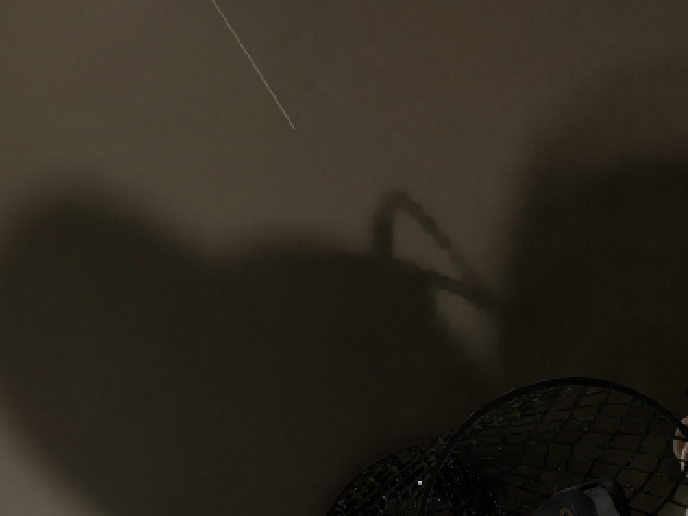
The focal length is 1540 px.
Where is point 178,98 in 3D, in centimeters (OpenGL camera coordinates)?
(-6.7, 6.4, -62.3)

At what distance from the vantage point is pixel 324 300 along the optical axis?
65.1 cm

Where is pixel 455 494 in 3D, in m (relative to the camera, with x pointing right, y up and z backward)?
(0.049, -0.103, -0.671)

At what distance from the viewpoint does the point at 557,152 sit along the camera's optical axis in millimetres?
758

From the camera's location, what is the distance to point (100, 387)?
57.5 cm

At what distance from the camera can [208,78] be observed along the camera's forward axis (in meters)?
0.63

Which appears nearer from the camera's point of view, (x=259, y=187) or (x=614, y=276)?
(x=259, y=187)

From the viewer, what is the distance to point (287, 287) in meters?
0.64

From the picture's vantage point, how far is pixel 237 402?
613mm

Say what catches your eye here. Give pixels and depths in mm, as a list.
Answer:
- black wire mesh basket [466,502]: 676 mm

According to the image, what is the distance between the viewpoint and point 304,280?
2.120 ft

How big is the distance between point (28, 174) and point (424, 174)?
7.86 inches

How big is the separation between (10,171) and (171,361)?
9.7 centimetres

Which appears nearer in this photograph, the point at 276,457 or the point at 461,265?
the point at 276,457

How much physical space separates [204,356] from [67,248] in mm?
71

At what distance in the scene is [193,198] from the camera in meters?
0.62

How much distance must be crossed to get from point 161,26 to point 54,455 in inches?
7.15

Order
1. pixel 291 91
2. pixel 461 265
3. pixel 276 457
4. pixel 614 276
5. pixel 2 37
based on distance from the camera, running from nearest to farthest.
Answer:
1. pixel 2 37
2. pixel 276 457
3. pixel 291 91
4. pixel 461 265
5. pixel 614 276
